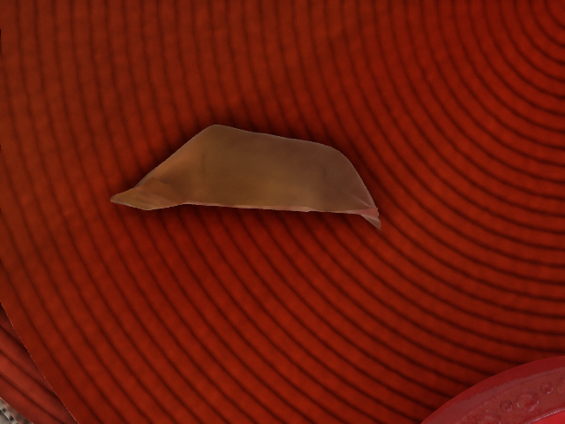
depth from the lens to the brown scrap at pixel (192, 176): 254 mm
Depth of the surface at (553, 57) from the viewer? 290 mm
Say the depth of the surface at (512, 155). 286 mm
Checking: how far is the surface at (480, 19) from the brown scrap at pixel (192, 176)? 100 mm
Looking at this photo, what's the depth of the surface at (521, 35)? 289 mm
